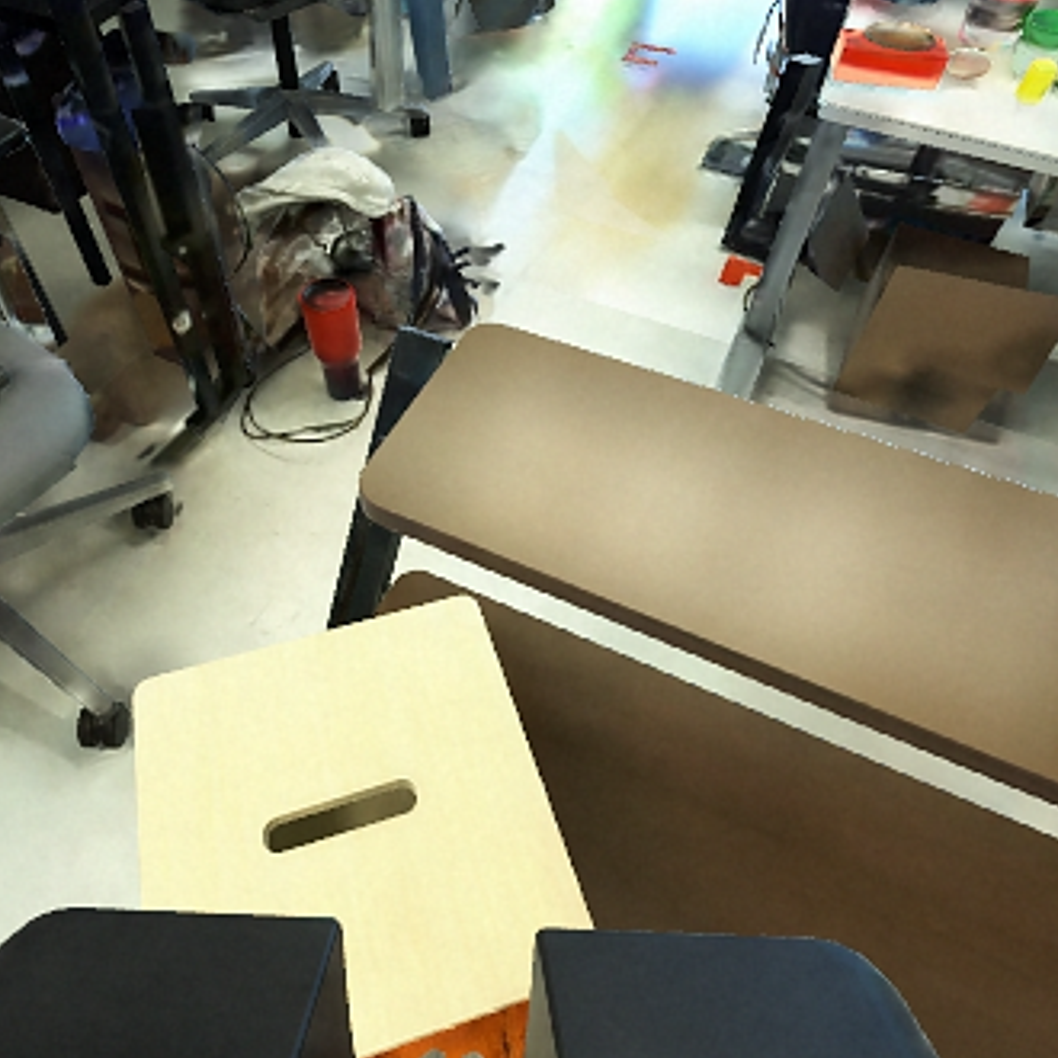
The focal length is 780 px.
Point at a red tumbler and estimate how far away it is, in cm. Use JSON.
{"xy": [341, 383], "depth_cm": 152.5}
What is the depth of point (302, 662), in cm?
32.8
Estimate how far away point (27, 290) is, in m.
1.027
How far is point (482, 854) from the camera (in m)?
0.281
